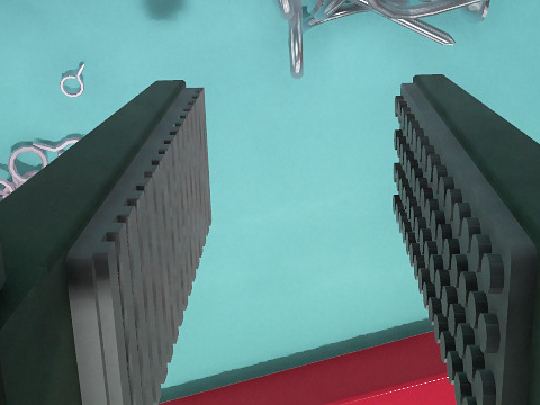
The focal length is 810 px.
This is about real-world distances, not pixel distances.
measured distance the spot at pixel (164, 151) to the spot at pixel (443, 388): 14.2 cm
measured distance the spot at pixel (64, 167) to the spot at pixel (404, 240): 5.2 cm
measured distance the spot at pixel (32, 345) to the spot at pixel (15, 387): 0.4 cm
